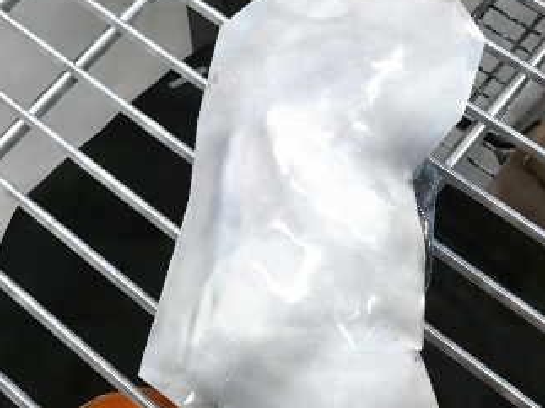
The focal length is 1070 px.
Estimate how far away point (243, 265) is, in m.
0.23
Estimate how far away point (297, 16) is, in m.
0.28
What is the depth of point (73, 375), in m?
0.61
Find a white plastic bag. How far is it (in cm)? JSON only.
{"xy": [270, 257], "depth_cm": 23.1}
